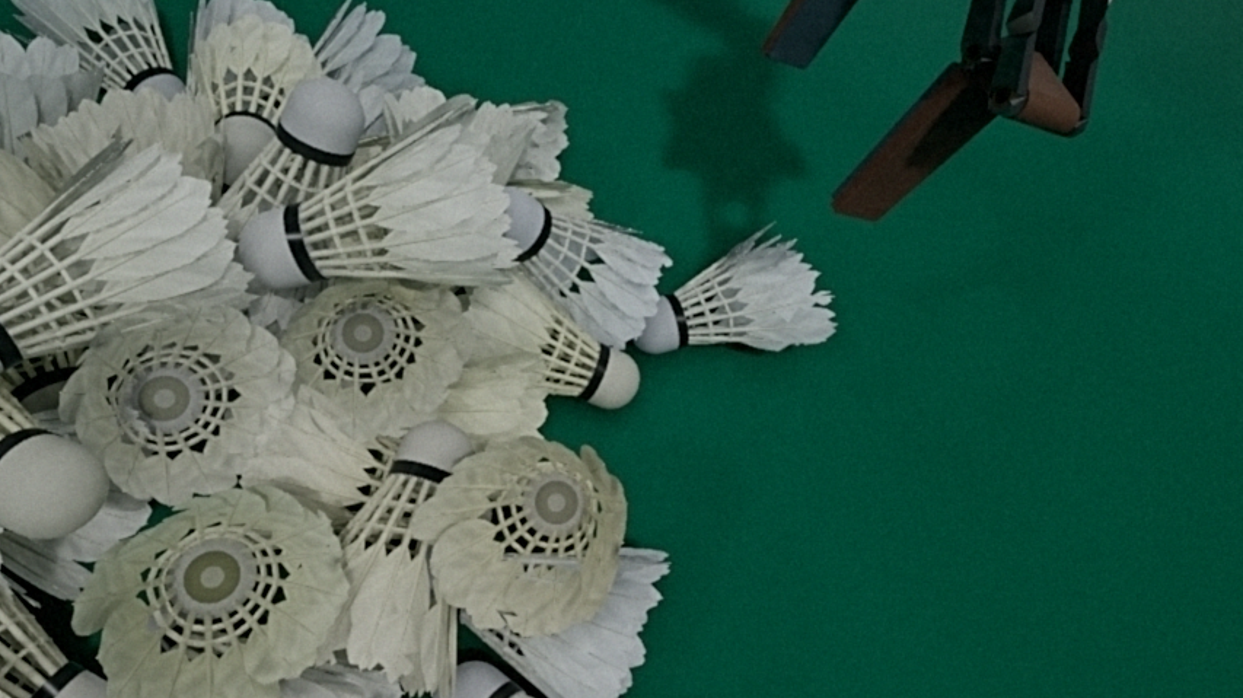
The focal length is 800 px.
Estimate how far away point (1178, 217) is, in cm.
56.9
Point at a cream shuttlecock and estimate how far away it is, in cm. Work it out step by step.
Pixel: (477, 477)
Edges: (413, 516), (617, 552)
Apparent size = √((617 - 413)² + (552 - 516)²) = 207 px
Real size ≈ 6.3 cm
Distance = focal length × real size / apparent size = 800 × 6.3 / 207 = 24.3 cm
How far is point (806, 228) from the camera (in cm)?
46.4
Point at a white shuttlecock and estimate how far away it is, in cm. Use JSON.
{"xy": [761, 289], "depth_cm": 36.4}
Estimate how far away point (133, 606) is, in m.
0.214
